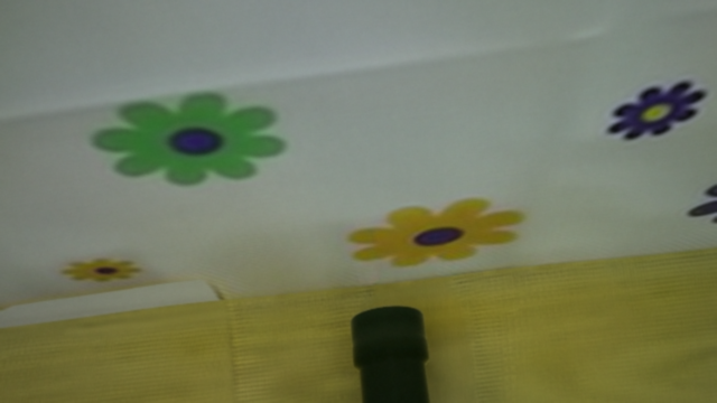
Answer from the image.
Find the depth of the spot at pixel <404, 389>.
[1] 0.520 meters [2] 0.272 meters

[2]

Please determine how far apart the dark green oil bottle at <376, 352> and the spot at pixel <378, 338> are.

0.005 meters

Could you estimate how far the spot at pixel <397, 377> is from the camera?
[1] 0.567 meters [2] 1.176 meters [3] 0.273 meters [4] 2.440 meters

[3]

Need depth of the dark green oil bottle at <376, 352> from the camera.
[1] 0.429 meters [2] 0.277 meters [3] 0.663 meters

[2]

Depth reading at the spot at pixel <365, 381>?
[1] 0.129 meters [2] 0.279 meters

[2]

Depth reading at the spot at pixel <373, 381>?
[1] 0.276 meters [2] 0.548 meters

[1]

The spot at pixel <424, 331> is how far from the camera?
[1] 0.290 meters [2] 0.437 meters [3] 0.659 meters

[1]

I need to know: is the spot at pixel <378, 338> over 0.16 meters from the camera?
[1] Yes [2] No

[1]

